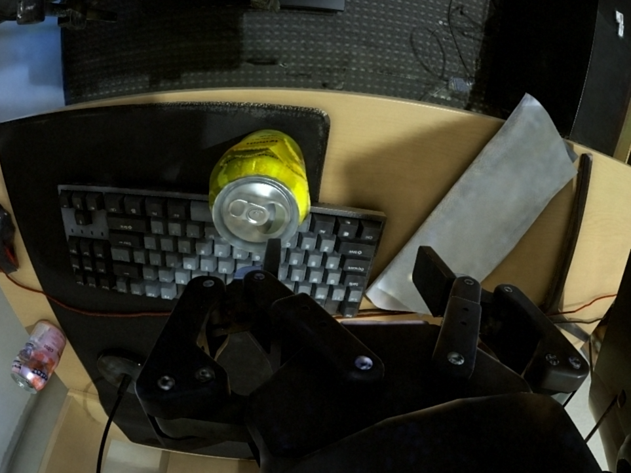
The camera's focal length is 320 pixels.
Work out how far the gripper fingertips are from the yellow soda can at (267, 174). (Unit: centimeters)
That's about 6.4 centimeters.

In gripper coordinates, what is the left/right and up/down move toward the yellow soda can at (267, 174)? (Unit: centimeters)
To line the gripper up with the yellow soda can at (267, 174) in its own frame, it should move 4.5 centimeters left and 3.6 centimeters up.

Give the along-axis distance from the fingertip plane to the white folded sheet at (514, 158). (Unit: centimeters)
I'd say 12.4 centimeters.

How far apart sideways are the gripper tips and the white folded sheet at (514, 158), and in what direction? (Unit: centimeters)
Roughly 19.6 centimeters right for the white folded sheet at (514, 158).

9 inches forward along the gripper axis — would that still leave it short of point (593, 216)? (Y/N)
N

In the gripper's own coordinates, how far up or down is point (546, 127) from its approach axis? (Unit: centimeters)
The gripper's vertical error to point (546, 127), expressed in its own frame, is 8.5 centimeters up.

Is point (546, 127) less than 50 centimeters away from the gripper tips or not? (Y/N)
Y

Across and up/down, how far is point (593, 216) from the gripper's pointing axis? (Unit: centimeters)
The alignment correction needed for point (593, 216) in the gripper's frame is 41.6 centimeters right and 2.2 centimeters down.

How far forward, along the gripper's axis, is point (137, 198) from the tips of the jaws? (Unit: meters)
About 0.126 meters.

